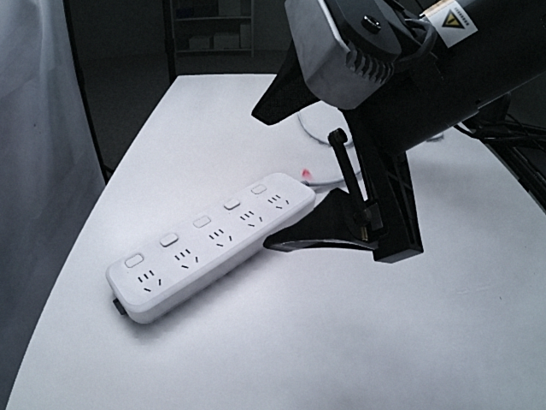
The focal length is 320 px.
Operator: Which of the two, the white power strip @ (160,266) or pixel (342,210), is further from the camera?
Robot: The white power strip @ (160,266).
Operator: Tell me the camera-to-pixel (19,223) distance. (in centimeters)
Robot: About 56.1 cm.
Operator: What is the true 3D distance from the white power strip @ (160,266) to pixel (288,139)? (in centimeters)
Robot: About 33.0 cm.
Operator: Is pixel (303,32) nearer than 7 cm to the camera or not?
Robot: No.
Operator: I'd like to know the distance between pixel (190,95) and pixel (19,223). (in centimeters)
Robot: About 49.5 cm.
